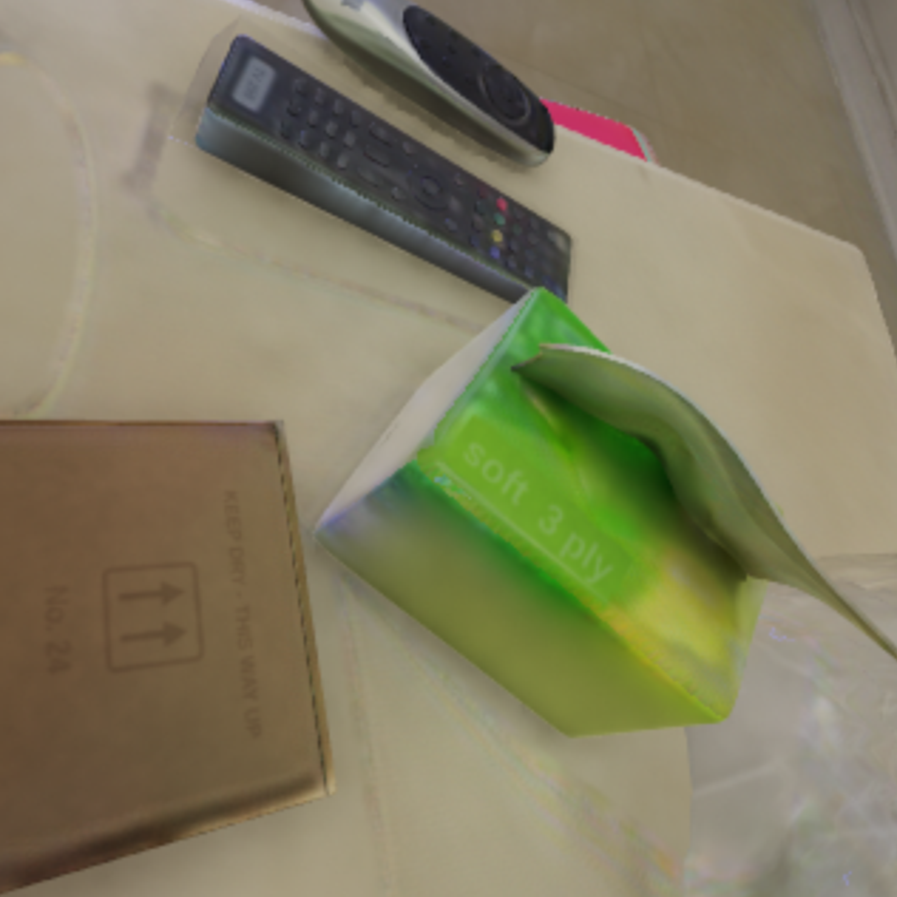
**How do the brown cardboard box and the black remote located at (322, 140) compare, which is closer to the camera?**
the brown cardboard box

**Looking at this photo, what's the depth of the green tissue pack? Roughly is fine. Don't use digits.**
twenty-two centimetres

